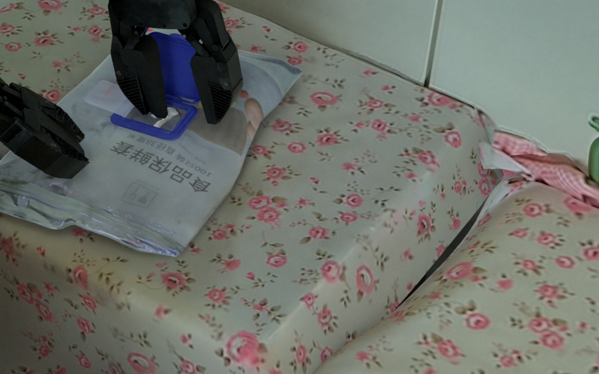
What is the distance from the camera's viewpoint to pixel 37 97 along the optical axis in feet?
4.269

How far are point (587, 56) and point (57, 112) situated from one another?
0.509 meters

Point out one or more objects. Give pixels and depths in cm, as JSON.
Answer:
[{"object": "pink checked cloth", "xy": [530, 158], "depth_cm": 145.5}]

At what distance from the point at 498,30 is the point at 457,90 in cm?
9.6

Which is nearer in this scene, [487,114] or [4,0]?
[487,114]

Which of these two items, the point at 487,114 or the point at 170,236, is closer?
the point at 170,236

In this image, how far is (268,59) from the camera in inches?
56.79

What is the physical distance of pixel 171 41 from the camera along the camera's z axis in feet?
4.568

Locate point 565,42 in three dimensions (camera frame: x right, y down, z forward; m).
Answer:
(0.259, -0.141, 1.378)

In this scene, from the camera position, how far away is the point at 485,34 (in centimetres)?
142.8

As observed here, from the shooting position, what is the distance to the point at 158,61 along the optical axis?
1.359m

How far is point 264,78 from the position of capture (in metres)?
1.419

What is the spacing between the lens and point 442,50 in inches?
57.88

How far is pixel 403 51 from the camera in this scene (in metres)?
1.503

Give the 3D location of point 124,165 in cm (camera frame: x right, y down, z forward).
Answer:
(-16.4, -2.0, 132.5)

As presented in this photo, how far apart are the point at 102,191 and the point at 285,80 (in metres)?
0.243

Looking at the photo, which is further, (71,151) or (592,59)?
(592,59)

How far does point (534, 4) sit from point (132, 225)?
44.4 cm
